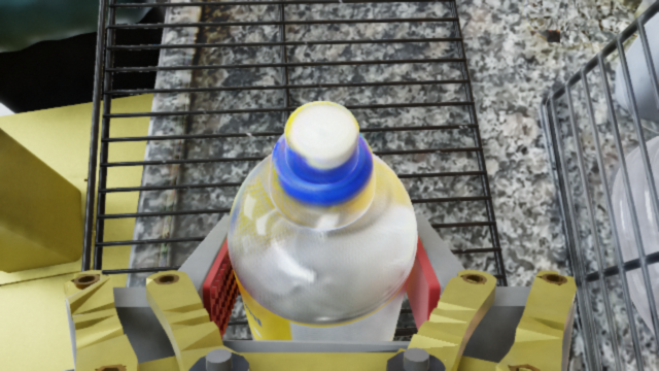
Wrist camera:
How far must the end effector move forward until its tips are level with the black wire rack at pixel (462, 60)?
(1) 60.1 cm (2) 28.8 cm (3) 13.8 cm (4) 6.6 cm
2
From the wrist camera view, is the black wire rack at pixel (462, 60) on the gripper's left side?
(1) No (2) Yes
1
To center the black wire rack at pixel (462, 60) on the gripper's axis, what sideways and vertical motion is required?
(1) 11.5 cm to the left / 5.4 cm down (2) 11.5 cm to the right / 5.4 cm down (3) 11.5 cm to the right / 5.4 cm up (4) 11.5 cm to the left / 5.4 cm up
3
